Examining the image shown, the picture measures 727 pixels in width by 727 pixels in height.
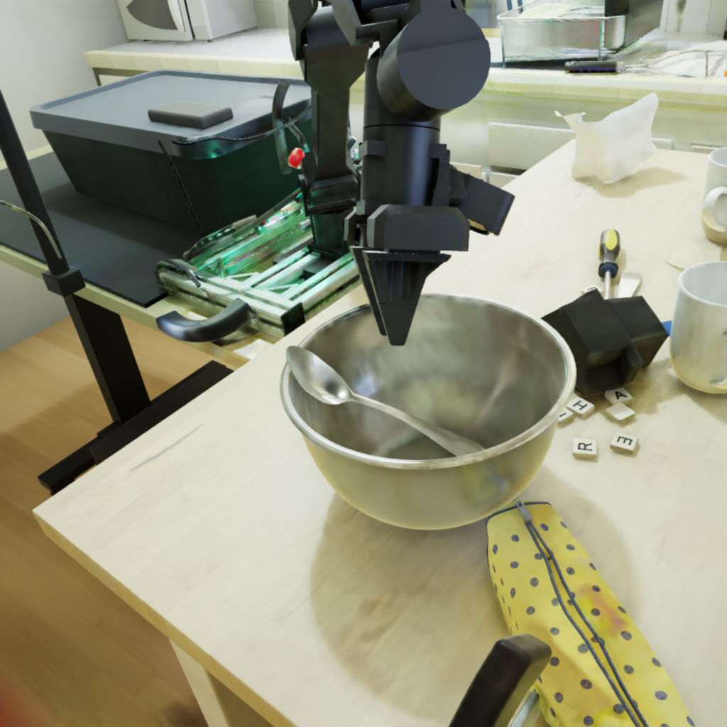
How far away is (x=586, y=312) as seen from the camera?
2.102ft

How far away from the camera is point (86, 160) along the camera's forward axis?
4.286ft

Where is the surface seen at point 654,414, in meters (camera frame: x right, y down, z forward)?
(0.259, 0.045, 0.613)

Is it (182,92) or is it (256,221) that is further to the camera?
(182,92)

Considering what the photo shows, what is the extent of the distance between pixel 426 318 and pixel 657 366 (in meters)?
0.243

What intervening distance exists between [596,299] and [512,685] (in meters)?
0.427

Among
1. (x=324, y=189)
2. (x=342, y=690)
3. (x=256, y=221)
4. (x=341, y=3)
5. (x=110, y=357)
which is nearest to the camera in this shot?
(x=342, y=690)

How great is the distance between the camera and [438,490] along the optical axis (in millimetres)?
446

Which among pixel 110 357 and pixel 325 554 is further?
pixel 110 357

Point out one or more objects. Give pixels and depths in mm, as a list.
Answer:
- crumpled white sheet [599,148]: 1010 mm
- bar clamp [510,684]: 309 mm

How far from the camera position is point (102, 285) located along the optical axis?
1.073 m

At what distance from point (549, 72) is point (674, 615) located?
1426 mm

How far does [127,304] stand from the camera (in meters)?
1.029

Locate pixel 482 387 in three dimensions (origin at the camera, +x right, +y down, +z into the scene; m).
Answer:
(0.105, 0.022, 0.609)

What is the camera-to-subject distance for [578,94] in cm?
155.4

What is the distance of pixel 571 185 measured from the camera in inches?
41.83

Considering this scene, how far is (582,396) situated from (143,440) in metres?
0.419

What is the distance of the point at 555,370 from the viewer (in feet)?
1.719
